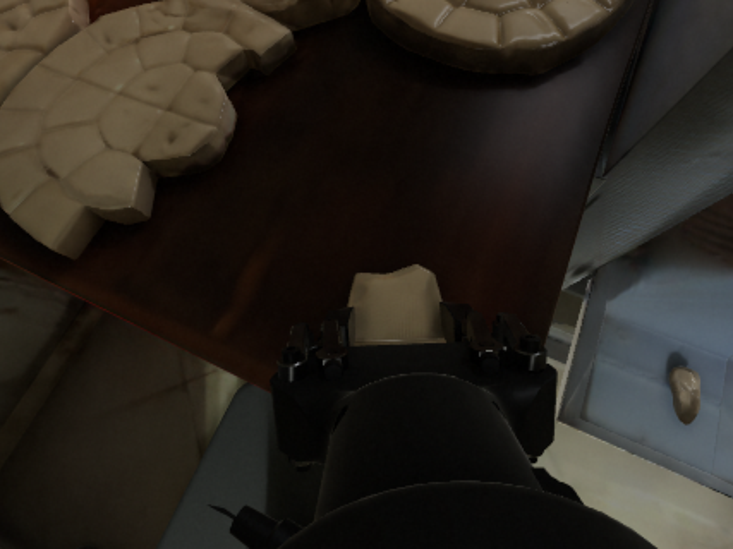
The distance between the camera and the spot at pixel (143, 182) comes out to 287 millimeters.
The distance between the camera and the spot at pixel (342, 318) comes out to 188 millimeters.
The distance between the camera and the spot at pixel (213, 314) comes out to 268 millimeters.
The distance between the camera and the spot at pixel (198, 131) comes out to 292 millimeters.
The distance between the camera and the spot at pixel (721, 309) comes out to 554 millimeters.
